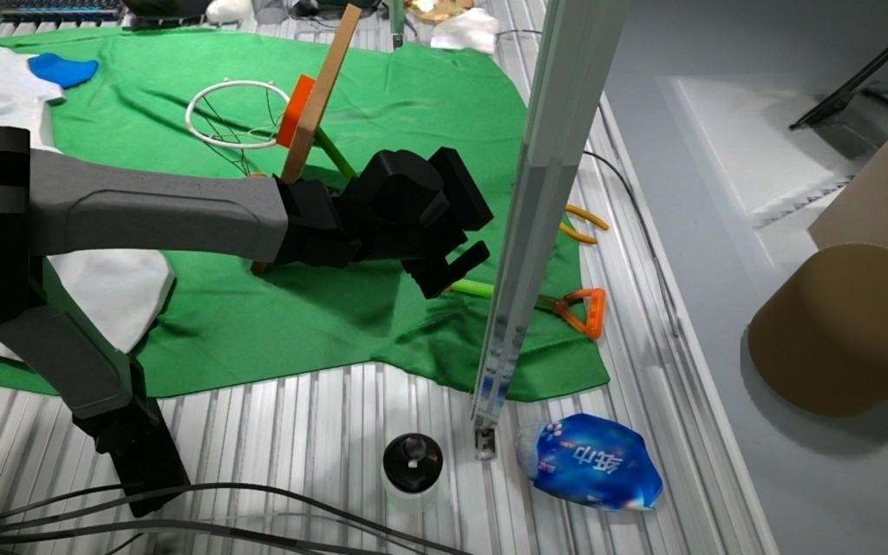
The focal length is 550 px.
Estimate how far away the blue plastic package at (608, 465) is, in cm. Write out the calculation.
Physical span ~ 17.9 cm
Opposite edges: (516, 439), (662, 481)
Apparent span = sqrt((662 - 516)**2 + (481 - 439)**2) = 152 px
Distance from the camera = focal length * physical span / apparent span = 550 * 17.9 / 152 = 64.8 cm
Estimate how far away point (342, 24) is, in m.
0.717
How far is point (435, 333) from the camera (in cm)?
78.6
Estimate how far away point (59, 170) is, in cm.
39.1
